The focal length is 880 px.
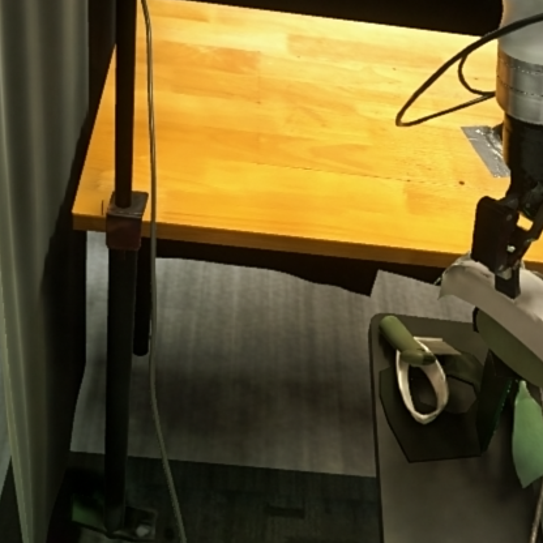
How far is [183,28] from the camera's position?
4.739ft

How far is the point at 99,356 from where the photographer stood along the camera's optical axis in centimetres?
202.4

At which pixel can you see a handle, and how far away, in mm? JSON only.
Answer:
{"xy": [426, 359], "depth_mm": 945}

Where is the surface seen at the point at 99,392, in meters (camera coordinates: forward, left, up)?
(1.951, 0.383, -0.269)

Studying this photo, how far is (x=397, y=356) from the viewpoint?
0.967 m

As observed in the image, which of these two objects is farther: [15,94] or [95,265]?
[95,265]

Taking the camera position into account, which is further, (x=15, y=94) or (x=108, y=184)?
(x=108, y=184)

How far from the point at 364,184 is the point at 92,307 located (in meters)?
1.109

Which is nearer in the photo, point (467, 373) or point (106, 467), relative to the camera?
point (467, 373)

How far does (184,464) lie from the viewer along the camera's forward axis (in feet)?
6.060

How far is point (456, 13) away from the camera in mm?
1755

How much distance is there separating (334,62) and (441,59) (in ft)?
0.638

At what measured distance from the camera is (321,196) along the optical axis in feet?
3.833

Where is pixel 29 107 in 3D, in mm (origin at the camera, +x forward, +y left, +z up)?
(984, 272, 184)

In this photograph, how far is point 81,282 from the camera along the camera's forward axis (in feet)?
5.717

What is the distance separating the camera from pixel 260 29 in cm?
147.7

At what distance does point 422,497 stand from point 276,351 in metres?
1.255

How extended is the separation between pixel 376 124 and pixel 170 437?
89.8cm
